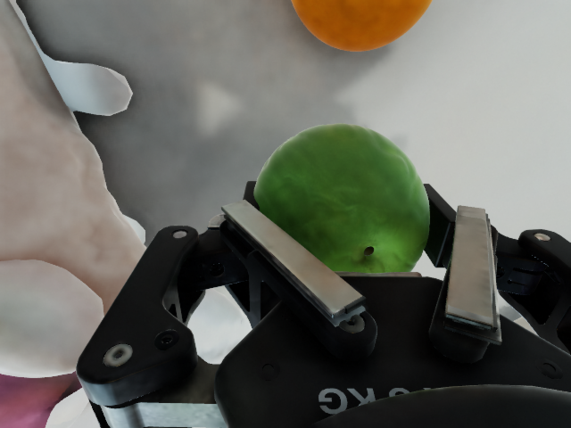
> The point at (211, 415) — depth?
7.6 cm.
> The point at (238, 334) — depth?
18.0 cm.
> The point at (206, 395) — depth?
7.5 cm.
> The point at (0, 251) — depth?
11.3 cm.
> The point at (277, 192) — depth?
13.0 cm.
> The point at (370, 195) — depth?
11.9 cm.
